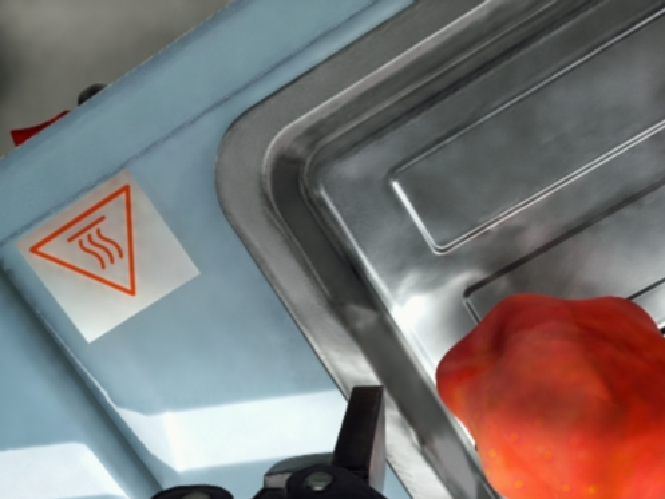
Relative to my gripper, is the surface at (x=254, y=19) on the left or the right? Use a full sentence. For alignment with the surface at (x=254, y=19), the direction of travel is left.
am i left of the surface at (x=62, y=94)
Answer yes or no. No.
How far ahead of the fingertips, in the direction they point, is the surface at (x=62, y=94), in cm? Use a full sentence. Along where the gripper points, the separation between its tips and the surface at (x=62, y=94) is 21.3 cm.
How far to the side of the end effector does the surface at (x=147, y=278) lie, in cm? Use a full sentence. Taken left-right from the claw, the surface at (x=147, y=278) is located 10.2 cm left.
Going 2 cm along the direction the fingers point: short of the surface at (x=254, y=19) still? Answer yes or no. No.
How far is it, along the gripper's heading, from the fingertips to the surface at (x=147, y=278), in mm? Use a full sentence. Moving straight along its axis, the tool tip reaches the level of the surface at (x=147, y=278) after 8 mm.
